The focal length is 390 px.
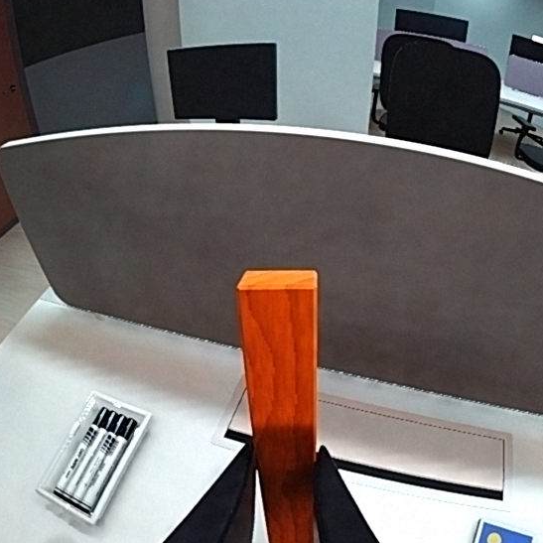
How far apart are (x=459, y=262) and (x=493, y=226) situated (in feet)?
0.171

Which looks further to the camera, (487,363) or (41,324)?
(41,324)

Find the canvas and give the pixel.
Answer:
(493, 542)

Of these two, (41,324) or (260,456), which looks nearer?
(260,456)

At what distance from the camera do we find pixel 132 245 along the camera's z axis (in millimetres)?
488

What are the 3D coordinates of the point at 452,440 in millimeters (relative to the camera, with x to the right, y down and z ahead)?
(234, 214, 426)

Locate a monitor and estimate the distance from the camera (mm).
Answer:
[207, 76], 890 mm

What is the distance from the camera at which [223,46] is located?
0.827 meters

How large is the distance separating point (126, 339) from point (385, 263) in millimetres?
440

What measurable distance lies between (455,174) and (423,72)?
1.326 metres

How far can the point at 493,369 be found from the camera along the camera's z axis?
40.3 cm

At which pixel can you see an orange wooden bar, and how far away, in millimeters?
(268,361), 81 millimeters

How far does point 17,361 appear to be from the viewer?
1.902 feet

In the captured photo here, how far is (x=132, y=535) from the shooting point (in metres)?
0.356

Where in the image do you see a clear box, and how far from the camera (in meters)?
[73, 433], 0.434 meters

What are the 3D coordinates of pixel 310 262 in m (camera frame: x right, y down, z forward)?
(0.041, -0.010, 0.408)

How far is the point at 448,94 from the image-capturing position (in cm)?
133.9

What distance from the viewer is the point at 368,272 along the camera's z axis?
1.273 feet

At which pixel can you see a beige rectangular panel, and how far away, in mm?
[352, 439], 443 mm

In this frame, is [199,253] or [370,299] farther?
[199,253]

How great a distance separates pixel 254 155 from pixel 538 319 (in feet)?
1.096

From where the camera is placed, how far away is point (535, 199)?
0.272 meters
